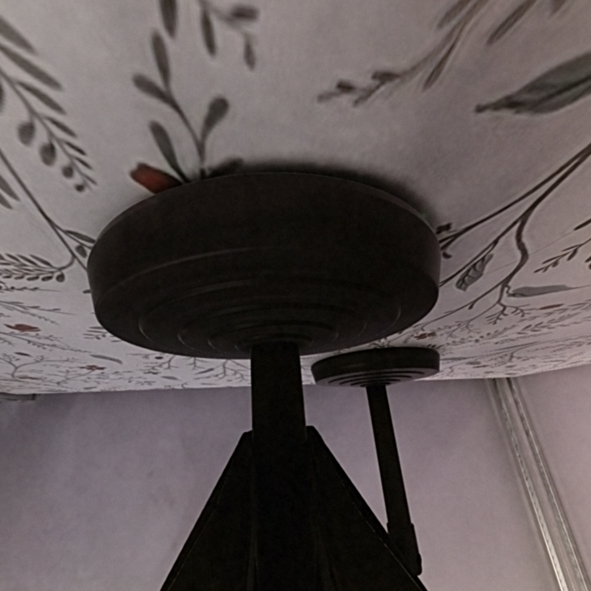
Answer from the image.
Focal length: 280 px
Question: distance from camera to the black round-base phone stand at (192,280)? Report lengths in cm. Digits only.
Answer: 5.8

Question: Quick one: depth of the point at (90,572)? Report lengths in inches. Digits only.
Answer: 11.8

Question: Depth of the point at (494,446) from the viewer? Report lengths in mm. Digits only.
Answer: 460

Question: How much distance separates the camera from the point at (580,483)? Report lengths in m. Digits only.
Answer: 0.388

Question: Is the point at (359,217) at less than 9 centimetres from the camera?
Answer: yes

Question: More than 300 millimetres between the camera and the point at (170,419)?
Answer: yes

